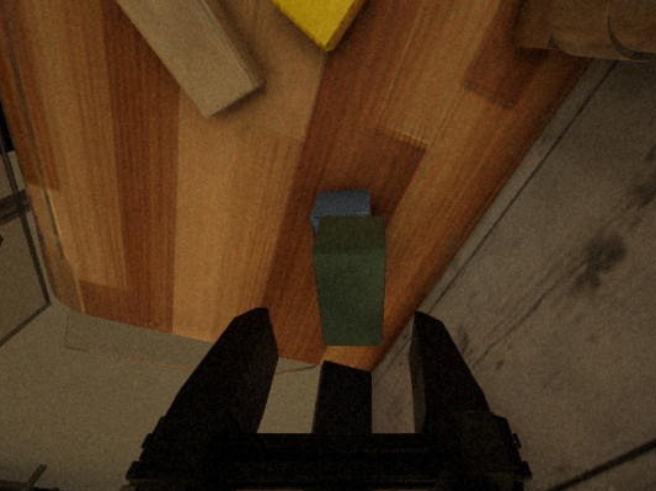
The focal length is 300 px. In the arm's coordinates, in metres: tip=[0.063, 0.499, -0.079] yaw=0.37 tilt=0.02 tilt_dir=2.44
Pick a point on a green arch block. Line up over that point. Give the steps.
Green arch block: pixel (356, 240)
Going straight down, the gripper lands at: (346, 294)
Gap right in the picture ≈ 0.004 m
Gap up in the picture ≈ 0.024 m
Picture right, in the arm's axes = (cos(yaw), sin(yaw)) = (cos(0.37), sin(0.37)) = (0.932, 0.362)
Picture up, in the arm's axes = (-sin(yaw), cos(yaw)) = (-0.362, 0.932)
Move = gap right × picture right + gap up × picture up = 0.004 × (0.932, 0.362) + 0.024 × (-0.362, 0.932) = (-0.005, 0.024) m
Goal = tip + move = (0.063, 0.499) + (-0.005, 0.024) = (0.058, 0.523) m
Length of the move = √((-0.005)² + 0.024²) = 0.025 m
Lined up already (within 0.02 m)? 0.025 ≥ 0.02, so no
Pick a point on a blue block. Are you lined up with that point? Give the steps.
Blue block: pixel (351, 197)
Going straight down, the gripper lands at: (346, 294)
Gap right in the picture ≈ 0.000 m
Gap up in the picture ≈ 0.023 m
Picture right, in the arm's axes = (cos(yaw), sin(yaw)) = (cos(0.37), sin(0.37)) = (0.932, 0.362)
Picture up, in the arm's axes = (-sin(yaw), cos(yaw)) = (-0.362, 0.932)
Move = gap right × picture right + gap up × picture up = 0.000 × (0.932, 0.362) + 0.023 × (-0.362, 0.932) = (-0.008, 0.021) m
Goal = tip + move = (0.063, 0.499) + (-0.008, 0.021) = (0.055, 0.520) m
Length of the move = √((-0.008)² + 0.021²) = 0.022 m
Lined up (within 0.02 m)? 0.022 ≥ 0.02, so no
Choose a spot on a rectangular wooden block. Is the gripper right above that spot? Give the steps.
Rectangular wooden block: pixel (195, 62)
Going straight down, the gripper lands at: (346, 294)
Gap right in the picture ≈ -0.060 m
Gap up in the picture ≈ 0.084 m
Picture right, in the arm's axes = (cos(yaw), sin(yaw)) = (cos(0.37), sin(0.37)) = (0.932, 0.362)
Picture up, in the arm's axes = (-sin(yaw), cos(yaw)) = (-0.362, 0.932)
Move = gap right × picture right + gap up × picture up = -0.060 × (0.932, 0.362) + 0.084 × (-0.362, 0.932) = (-0.086, 0.057) m
Goal = tip + move = (0.063, 0.499) + (-0.086, 0.057) = (-0.023, 0.556) m
Length of the move = √((-0.086)² + 0.057²) = 0.103 m
Lined up (within 0.02 m)? 0.103 ≥ 0.02, so no
